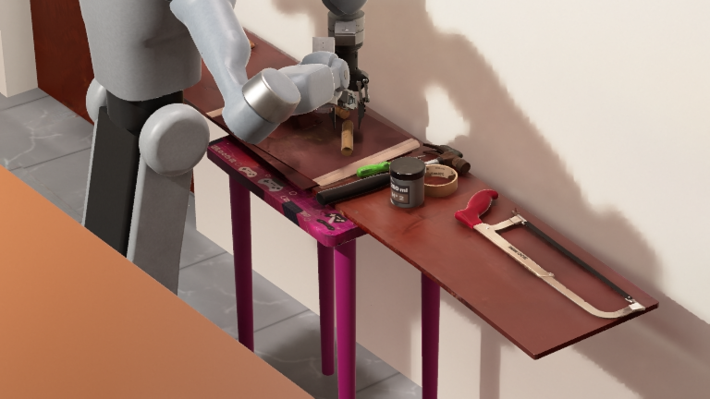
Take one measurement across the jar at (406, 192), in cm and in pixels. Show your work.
Real size ≈ 6.5 cm
Opposite edges: (391, 192), (424, 192)
Apparent size = 424 − 391 = 33 px
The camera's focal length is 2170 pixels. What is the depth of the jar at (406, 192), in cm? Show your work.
Depth = focal length × real size ÷ apparent size = 2170 × 6.5 ÷ 33 = 427.4 cm
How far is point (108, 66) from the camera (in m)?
4.15
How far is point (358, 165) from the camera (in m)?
4.42
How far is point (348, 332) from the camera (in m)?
4.40
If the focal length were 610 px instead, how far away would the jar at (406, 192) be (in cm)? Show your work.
Depth = focal length × real size ÷ apparent size = 610 × 6.5 ÷ 33 = 120.2 cm
